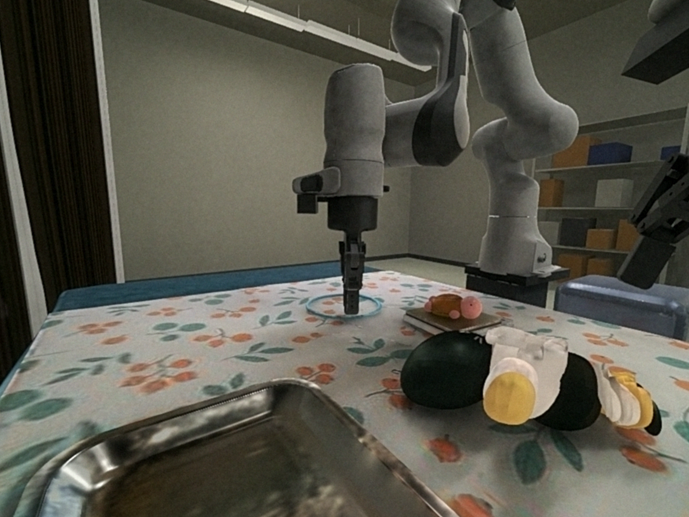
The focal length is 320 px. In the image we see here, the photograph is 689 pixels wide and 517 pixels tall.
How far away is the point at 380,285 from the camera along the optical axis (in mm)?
723

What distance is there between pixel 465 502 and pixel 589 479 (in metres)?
0.088

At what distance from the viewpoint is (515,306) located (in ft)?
1.867

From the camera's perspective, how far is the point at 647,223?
0.240m

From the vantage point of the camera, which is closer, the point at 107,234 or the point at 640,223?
the point at 640,223

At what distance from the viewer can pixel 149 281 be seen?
74.4cm

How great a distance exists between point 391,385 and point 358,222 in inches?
8.61

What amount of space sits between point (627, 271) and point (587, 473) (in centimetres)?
14.8

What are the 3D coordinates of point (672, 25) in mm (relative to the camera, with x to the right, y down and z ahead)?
(195, -139, 187)

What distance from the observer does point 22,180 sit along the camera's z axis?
753 mm

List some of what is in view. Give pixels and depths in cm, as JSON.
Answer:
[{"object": "blue ring", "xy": [330, 315], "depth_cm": 50.1}, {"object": "black white plush toy", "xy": [449, 358], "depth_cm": 25.3}, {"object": "orange turtle toy", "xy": [454, 306], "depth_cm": 45.1}]

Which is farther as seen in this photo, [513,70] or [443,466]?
[513,70]

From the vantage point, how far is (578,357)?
0.244 m

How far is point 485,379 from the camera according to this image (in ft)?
0.811

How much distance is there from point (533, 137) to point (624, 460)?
0.661 m

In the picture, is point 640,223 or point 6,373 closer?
point 640,223

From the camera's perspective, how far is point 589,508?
185 mm

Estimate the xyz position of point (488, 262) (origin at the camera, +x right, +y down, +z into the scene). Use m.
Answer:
(0.367, 0.010, 0.804)
